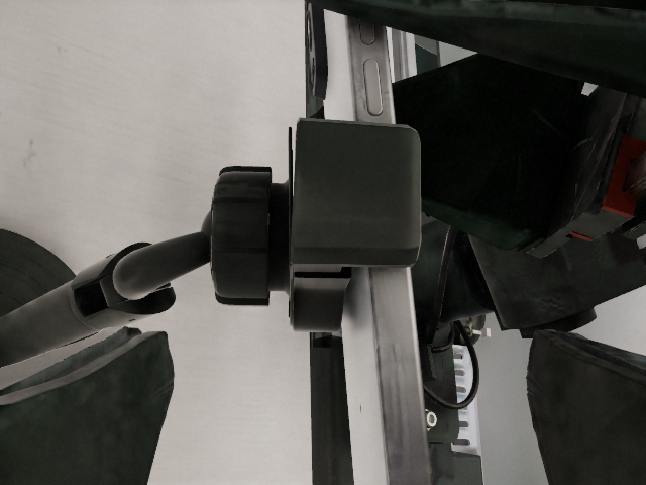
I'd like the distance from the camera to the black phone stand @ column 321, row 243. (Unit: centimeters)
12
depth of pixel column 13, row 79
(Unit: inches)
14
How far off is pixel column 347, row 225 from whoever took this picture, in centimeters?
12
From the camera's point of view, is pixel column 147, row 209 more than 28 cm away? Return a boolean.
True
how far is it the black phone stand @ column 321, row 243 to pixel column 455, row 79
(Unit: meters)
0.13
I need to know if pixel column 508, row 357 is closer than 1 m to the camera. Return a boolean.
True
